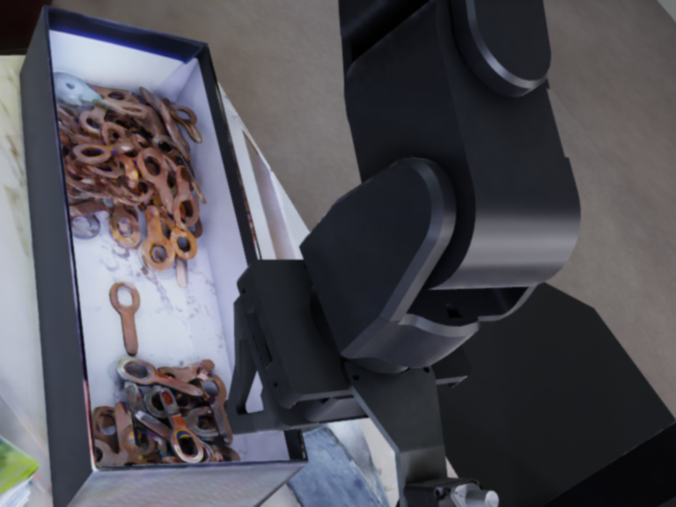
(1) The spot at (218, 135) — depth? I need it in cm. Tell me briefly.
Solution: That's 63.7 centimeters.
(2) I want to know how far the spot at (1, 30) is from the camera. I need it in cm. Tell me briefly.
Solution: I'd estimate 124.5 centimeters.
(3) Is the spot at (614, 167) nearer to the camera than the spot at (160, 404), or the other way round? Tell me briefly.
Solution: The spot at (160, 404), I think.
